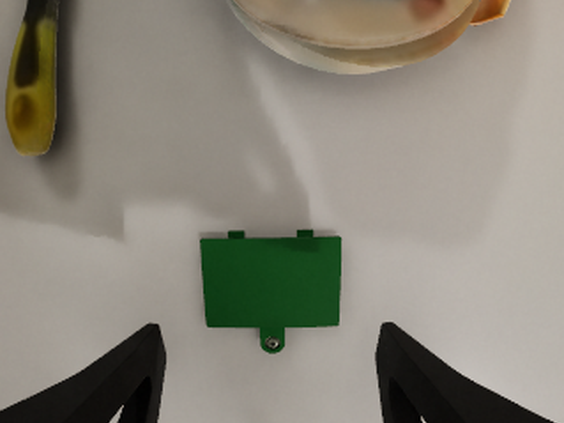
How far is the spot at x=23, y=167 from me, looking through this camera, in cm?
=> The depth is 12.4 cm.
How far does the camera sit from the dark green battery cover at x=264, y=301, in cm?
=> Around 13.0 cm.
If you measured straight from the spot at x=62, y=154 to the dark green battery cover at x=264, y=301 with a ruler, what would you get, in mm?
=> About 88 mm, straight-line.
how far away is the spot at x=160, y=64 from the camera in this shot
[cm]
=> It's roughly 11.8 cm from the lens.
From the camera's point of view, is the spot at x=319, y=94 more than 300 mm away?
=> nope
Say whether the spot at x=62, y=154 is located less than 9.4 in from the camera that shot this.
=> yep
